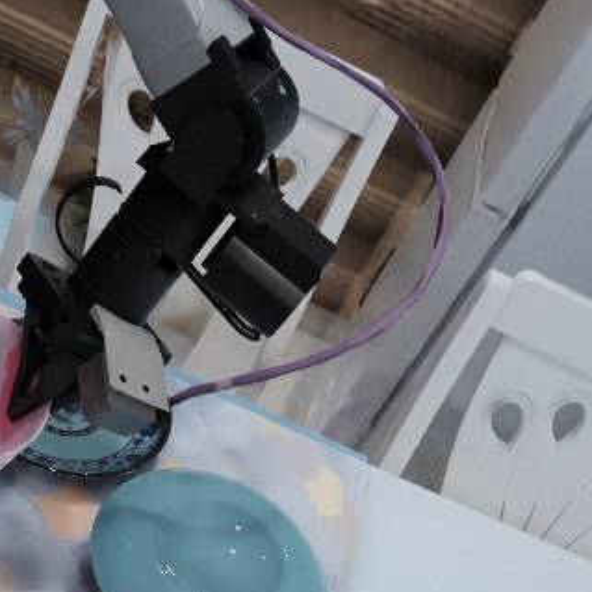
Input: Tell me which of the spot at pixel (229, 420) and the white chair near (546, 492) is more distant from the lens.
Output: The white chair near (546, 492) is the farther one.
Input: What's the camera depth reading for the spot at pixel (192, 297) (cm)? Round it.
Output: About 128 cm.
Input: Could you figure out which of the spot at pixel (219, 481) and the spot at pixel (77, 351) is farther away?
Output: The spot at pixel (219, 481), it's more distant.
